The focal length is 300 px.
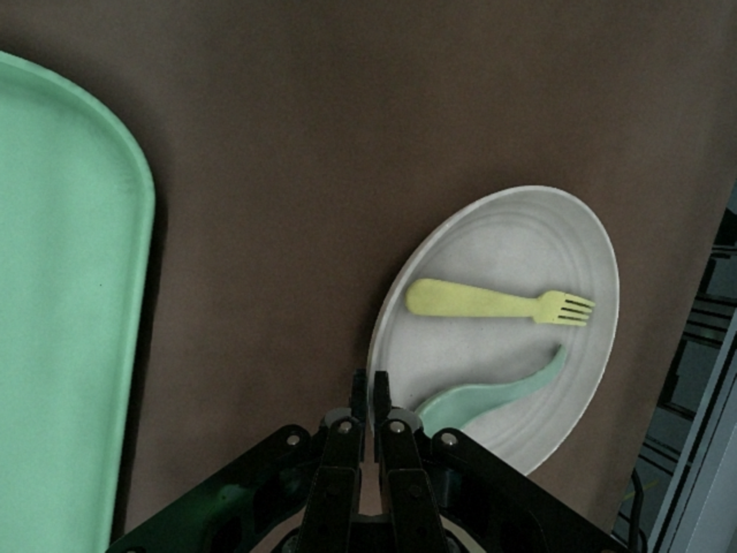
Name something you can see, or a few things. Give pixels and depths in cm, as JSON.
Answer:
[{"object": "yellow fork", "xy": [439, 290], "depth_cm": 16.3}, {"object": "light green spoon", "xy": [438, 409], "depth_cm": 19.0}]

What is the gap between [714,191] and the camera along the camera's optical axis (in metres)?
0.385

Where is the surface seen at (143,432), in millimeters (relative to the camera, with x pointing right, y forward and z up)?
(-100, 134, -70)

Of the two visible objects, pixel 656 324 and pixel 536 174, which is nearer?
pixel 536 174

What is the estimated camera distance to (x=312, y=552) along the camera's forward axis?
67 millimetres

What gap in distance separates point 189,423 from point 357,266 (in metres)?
0.112

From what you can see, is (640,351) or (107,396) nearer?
(107,396)

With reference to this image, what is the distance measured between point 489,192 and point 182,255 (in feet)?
0.603

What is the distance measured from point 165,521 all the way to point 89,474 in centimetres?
8.0

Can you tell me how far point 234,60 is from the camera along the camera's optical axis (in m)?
0.121

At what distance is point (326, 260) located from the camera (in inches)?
6.20

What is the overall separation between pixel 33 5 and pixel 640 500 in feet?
2.478

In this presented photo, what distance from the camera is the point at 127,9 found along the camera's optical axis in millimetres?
104

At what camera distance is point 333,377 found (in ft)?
0.571

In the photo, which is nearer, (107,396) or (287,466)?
(287,466)

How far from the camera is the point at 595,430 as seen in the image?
1.192 feet

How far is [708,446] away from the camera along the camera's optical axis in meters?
0.817

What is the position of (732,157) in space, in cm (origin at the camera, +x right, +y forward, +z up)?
(47.5, 39.0, 15.5)
